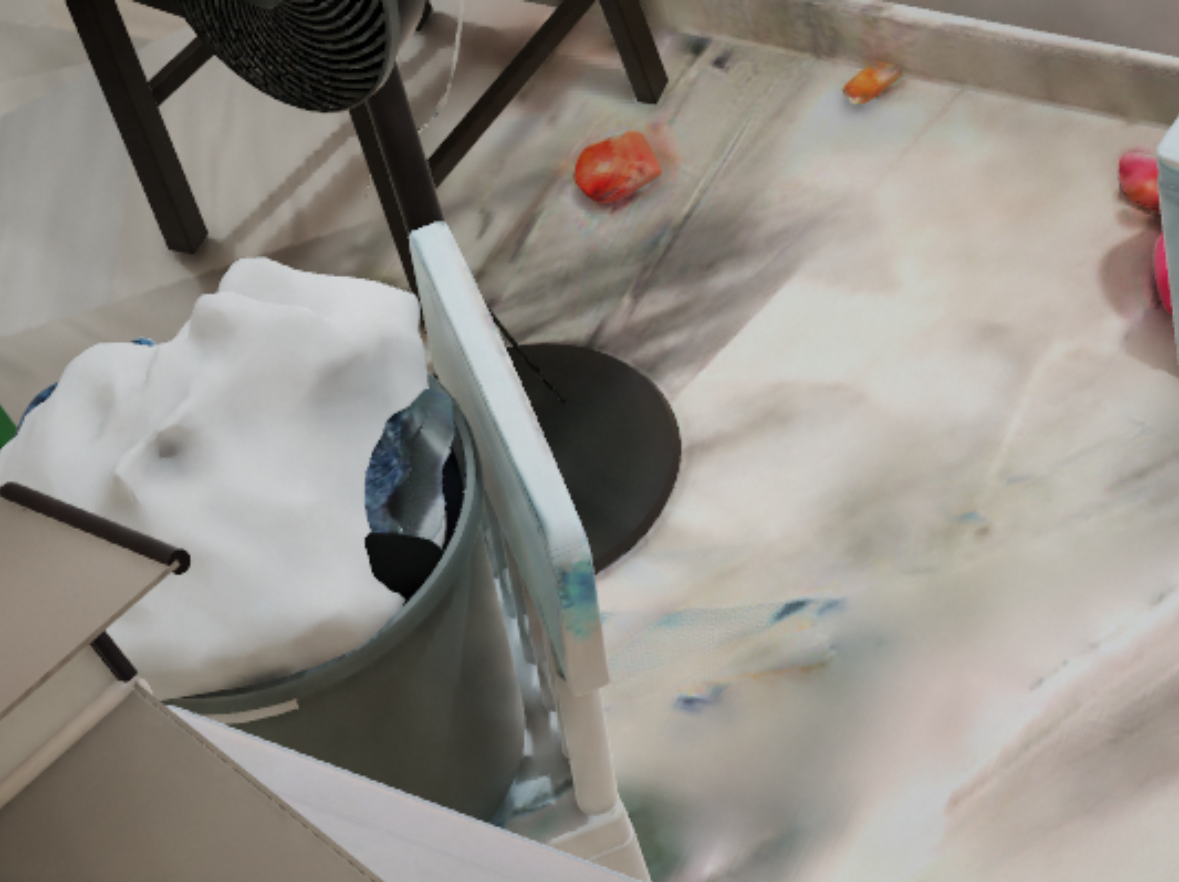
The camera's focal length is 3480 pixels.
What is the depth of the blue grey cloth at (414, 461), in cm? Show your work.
Real span ≈ 5.2 cm
Edges: (372, 456), (444, 465)
Span in the image = √((444 − 372)² + (465 − 456)²) = 73 px
Distance from the camera = focal length × real span ÷ span in the image = 3480 × 5.2 ÷ 73 = 247.9 cm
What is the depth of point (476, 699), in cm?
256.5
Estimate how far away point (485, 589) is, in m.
2.55
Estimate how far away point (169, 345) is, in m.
2.48
